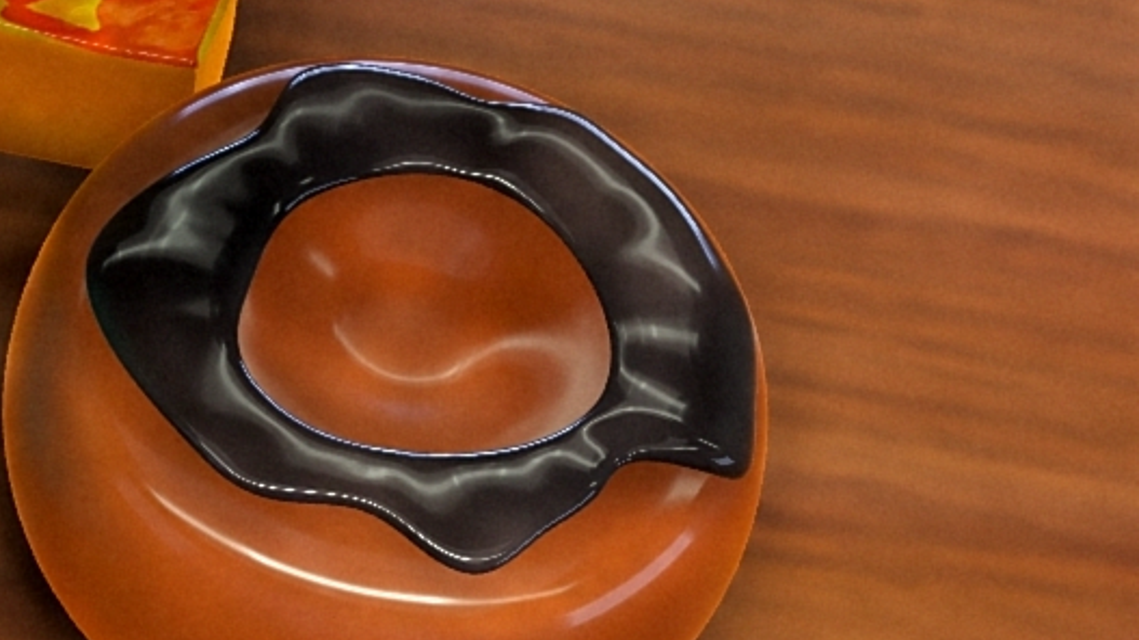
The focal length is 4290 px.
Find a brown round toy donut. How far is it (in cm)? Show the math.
Pixel: (186, 372)
Edge pixels: (13, 325), (756, 511)
Apparent span = √((756 − 13)² + (511 − 325)²) = 766 px
True span ≈ 5.9 cm
Distance from the camera = focal length × true span ÷ apparent span = 4290 × 5.9 ÷ 766 = 33.0 cm
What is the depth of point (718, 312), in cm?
33.4
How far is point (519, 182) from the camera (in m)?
0.340
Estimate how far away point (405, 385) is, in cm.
33.1
